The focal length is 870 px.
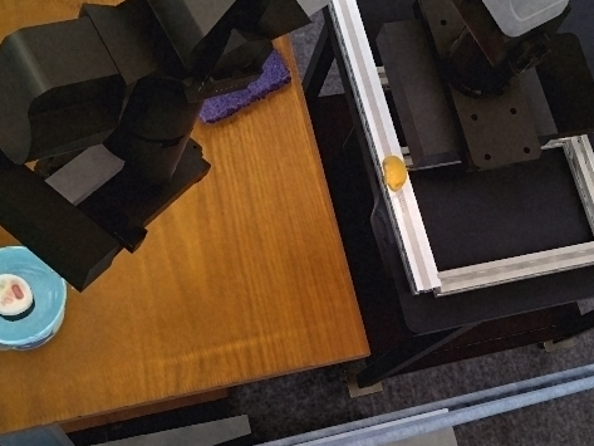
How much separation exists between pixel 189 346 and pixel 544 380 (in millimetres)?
311

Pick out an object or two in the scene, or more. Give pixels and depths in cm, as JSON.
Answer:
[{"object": "sushi", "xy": [4, 302], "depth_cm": 65.2}]

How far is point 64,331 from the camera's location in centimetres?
71.9

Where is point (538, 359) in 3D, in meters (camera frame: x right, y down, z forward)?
(0.432, 0.245, 1.542)

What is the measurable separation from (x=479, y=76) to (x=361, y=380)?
0.71m

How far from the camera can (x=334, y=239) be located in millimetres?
786

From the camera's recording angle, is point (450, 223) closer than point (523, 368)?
Yes

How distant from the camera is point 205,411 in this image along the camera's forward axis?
4.593ft

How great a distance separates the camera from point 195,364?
728 millimetres

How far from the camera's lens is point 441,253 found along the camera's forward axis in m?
0.84

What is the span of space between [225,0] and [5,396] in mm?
429

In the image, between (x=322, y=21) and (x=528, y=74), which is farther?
(x=322, y=21)

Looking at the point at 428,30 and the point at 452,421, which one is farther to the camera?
the point at 428,30

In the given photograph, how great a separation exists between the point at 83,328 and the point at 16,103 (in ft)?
1.10

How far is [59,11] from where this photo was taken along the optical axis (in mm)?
812

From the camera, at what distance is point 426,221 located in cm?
85.1

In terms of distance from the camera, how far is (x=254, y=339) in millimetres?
744

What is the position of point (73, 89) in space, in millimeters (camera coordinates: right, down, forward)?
(-107, -64, 417)
